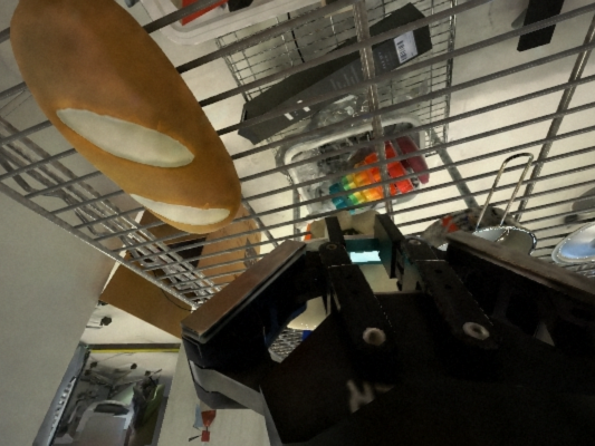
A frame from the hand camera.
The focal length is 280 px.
Prompt: Seen from the camera, which is farther off, the surface at <426, 352> or the surface at <174, 107>?
Response: The surface at <174, 107>, by depth.

Prompt: Is the surface at <230, 22> or the brown bread loaf at <121, 89> the nearer one?
Response: The brown bread loaf at <121, 89> is in front.

Prompt: For this image, determine the depth of the surface at <56, 187>.
Response: The depth is 21.4 cm.

Prompt: how far away is the surface at <318, 149> from the camera in this shot
Response: Somewhere near 75.1 cm.

Prompt: Depth comparison between the surface at <256, 113> and the surface at <537, 61>: which is farther?
Response: The surface at <256, 113> is the farther one.

Prompt: dist the brown bread loaf at <121, 89> to the surface at <230, 22>?
Response: It comes to 47.4 cm.

